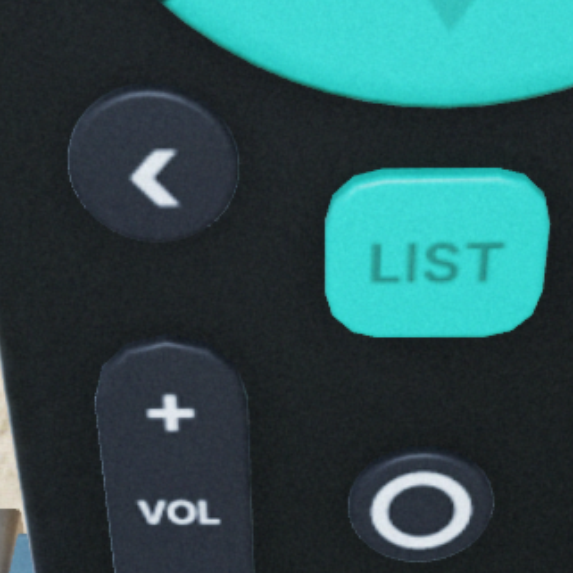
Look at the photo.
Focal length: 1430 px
- the spot at pixel <468, 149> distance to camera: 6.6cm
- the spot at pixel <274, 247> distance to camera: 6.8cm
- the spot at pixel <357, 379> distance to camera: 7.2cm
